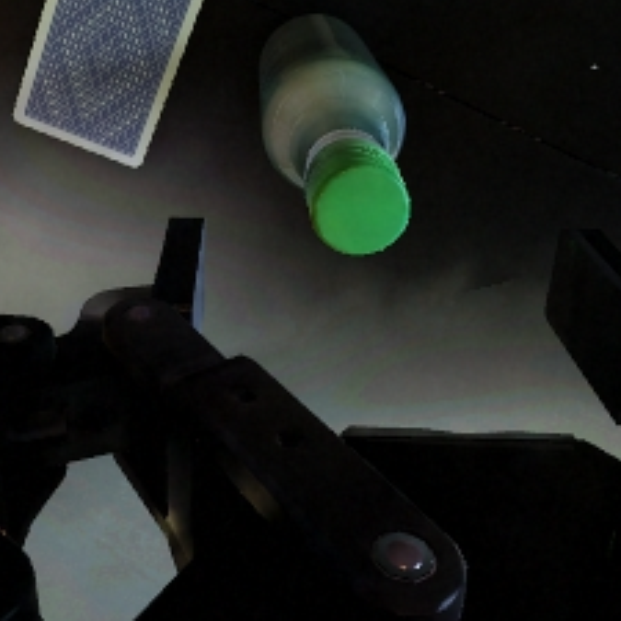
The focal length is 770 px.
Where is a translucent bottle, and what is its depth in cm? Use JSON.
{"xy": [324, 89], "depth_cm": 24.0}
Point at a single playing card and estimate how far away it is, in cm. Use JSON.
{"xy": [131, 31], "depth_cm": 34.0}
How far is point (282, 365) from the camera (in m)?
0.412
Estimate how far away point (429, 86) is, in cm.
34.8
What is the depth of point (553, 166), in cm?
36.1
